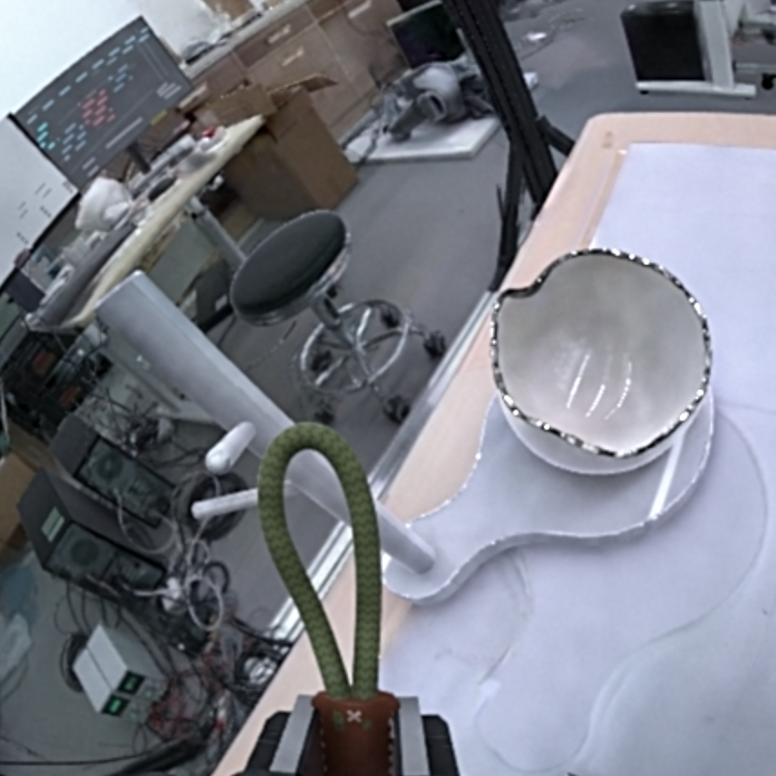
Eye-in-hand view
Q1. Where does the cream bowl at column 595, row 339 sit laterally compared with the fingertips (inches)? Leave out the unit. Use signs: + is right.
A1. 5.8

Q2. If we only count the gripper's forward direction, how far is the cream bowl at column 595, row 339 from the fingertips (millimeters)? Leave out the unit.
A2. 211

